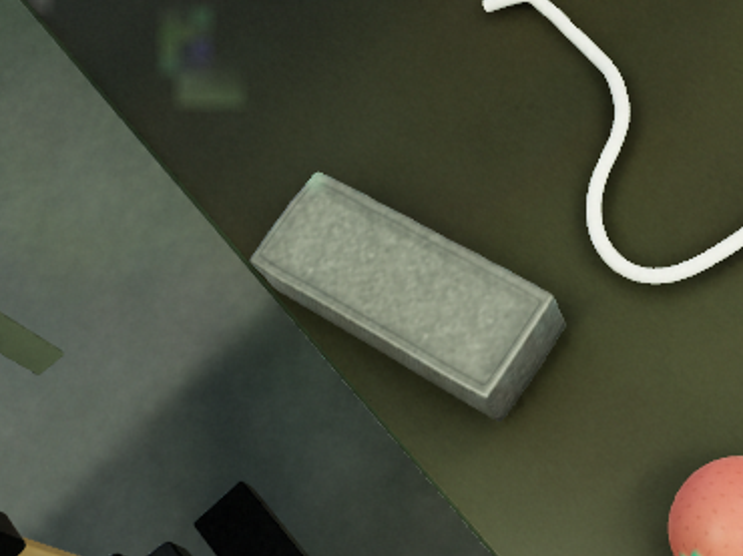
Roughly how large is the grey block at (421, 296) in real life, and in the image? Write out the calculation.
Physical size ≈ 12.9 cm
Edge pixels: (283, 214), (540, 367)
Apparent size = sqrt((540 - 283)^2 + (367 - 214)^2) = 299 px
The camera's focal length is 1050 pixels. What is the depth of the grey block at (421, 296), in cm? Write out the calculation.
Distance = focal length * physical size / apparent size = 1050 * 12.9 / 299 = 45.3 cm
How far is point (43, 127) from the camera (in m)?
1.546
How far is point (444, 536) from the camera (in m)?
1.166
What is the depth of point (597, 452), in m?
0.409
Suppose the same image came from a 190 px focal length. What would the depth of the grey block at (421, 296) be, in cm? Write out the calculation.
Distance = focal length * physical size / apparent size = 190 * 12.9 / 299 = 8.2 cm
